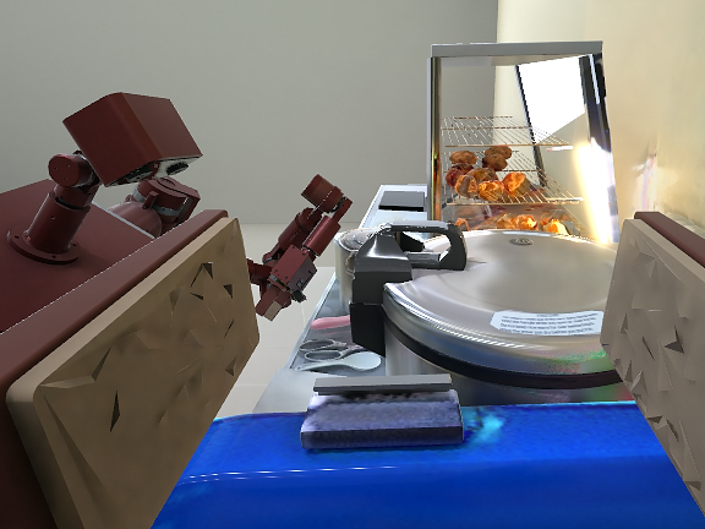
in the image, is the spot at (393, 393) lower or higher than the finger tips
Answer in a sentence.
In the image, the spot at (393, 393) appears lower than the finger tips.
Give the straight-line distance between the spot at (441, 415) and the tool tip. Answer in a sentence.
That's about 4.9 cm.
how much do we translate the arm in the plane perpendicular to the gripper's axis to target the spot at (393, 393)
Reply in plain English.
0.9 cm left and 4.6 cm down in the gripper's own frame.
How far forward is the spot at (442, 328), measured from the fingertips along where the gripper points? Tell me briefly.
32.8 cm.
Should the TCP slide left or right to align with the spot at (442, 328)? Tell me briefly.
Right, as far as I can tell.
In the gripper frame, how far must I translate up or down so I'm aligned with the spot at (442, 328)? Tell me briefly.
22.3 cm down relative to the gripper axis.
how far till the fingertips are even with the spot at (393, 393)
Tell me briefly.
Roughly 2.7 cm.
